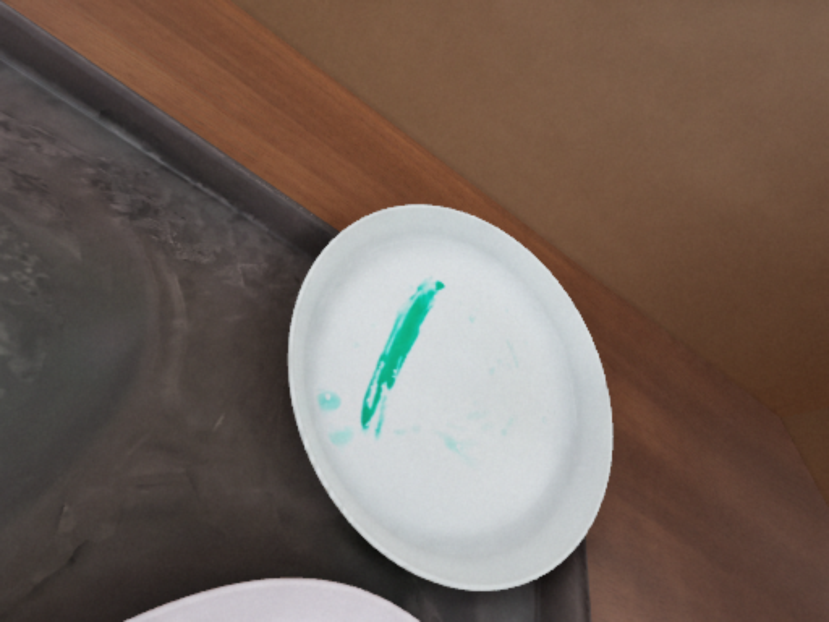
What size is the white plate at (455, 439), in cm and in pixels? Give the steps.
Real size ≈ 18.1 cm
Opposite edges: (369, 215), (531, 581)
Apparent size = sqrt((531 - 369)^2 + (581 - 215)^2) = 400 px
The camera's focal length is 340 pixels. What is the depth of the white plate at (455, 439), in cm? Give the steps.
Distance = focal length * real size / apparent size = 340 * 18.1 / 400 = 15.4 cm
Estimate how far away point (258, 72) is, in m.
0.265
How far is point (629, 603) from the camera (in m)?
0.189
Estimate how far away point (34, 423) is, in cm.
10.5
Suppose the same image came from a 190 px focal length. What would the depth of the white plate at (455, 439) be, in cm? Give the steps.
Distance = focal length * real size / apparent size = 190 * 18.1 / 400 = 8.6 cm
